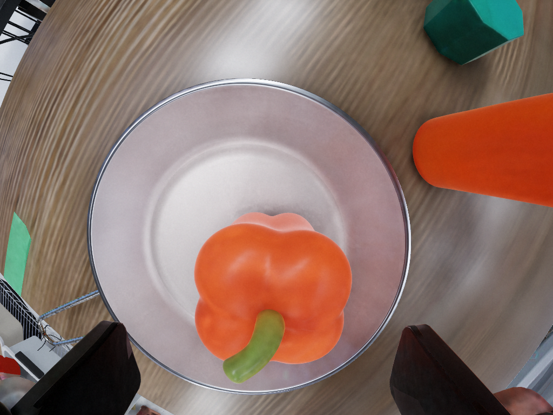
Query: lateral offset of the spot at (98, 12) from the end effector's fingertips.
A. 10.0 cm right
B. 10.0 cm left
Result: B.
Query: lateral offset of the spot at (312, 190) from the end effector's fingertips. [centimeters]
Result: 1.9 cm right.
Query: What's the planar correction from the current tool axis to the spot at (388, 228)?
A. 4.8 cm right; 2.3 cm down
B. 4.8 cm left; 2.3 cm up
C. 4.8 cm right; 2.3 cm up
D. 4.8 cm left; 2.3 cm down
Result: C.
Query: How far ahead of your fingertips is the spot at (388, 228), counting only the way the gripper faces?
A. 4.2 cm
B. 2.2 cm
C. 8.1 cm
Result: A.
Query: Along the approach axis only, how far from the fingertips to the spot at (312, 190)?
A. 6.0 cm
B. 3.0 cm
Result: A.
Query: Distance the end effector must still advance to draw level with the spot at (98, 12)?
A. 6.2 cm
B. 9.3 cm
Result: A.
